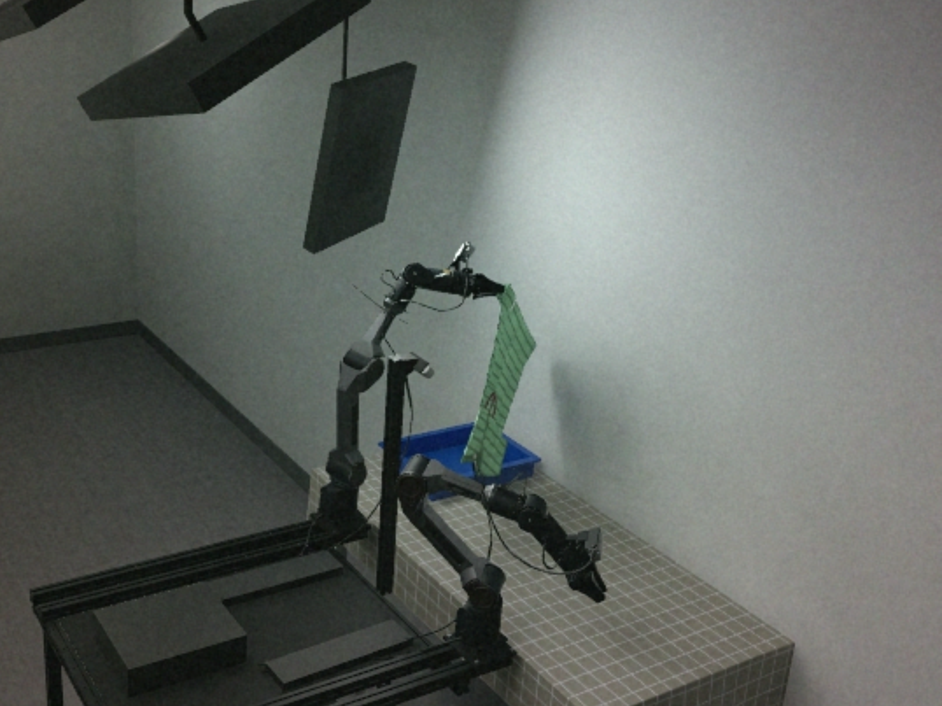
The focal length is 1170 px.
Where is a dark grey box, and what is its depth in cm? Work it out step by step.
Location: (160, 657)
Edge pixels: (105, 656), (232, 617)
Size in the image = sqrt((232 - 105)^2 + (656 - 617)^2) = 133 px
True size: about 27.3 cm
Depth = focal length * true size / size in the image = 1170 * 27.3 / 133 = 240.2 cm
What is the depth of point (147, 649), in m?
2.408
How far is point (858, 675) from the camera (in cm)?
248.9
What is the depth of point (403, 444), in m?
3.370
